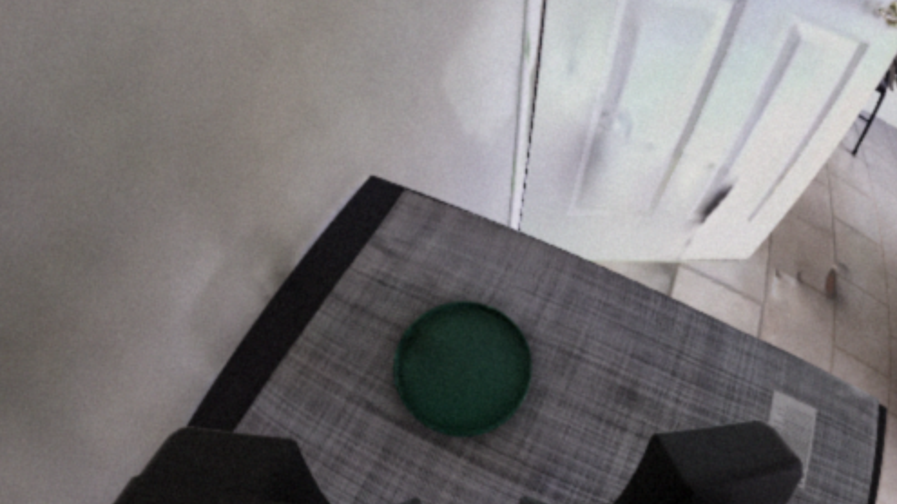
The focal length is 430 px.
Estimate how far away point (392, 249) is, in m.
0.315
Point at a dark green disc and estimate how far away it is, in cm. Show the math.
Pixel: (453, 347)
Edge pixels: (414, 320), (510, 416)
Apparent size = √((510 − 414)² + (416 − 320)²) = 136 px
Real size ≈ 8.8 cm
Distance from the camera = focal length × real size ÷ apparent size = 430 × 8.8 ÷ 136 = 27.8 cm
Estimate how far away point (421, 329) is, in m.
0.282
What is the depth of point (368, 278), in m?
0.303
